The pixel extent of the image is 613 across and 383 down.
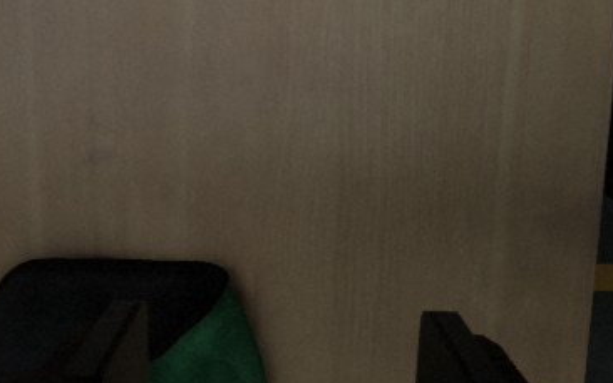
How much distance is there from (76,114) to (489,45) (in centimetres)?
24.6

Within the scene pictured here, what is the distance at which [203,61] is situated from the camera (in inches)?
15.91

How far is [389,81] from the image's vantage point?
40.8 centimetres

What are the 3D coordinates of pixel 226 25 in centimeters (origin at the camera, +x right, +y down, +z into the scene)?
(-4.6, -9.6, 40.1)

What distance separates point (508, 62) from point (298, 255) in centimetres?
16.7

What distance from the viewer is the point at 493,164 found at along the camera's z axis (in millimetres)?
418

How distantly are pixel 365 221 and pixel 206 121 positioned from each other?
0.371 feet

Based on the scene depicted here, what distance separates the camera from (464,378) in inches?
4.62

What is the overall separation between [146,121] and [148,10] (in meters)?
0.064

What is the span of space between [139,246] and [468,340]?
321 millimetres

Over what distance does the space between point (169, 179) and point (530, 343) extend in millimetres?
244

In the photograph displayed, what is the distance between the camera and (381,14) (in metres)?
0.401

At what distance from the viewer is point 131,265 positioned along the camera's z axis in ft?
1.378

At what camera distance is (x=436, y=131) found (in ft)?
1.358

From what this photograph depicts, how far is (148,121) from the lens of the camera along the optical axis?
41.0 centimetres

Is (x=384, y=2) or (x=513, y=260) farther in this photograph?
(x=513, y=260)

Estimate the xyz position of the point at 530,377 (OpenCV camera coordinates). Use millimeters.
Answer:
(140, 116, 444)

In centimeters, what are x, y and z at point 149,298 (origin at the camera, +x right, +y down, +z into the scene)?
(-9.6, 6.5, 42.2)

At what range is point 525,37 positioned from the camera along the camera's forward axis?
405mm

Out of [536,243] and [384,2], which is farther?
[536,243]
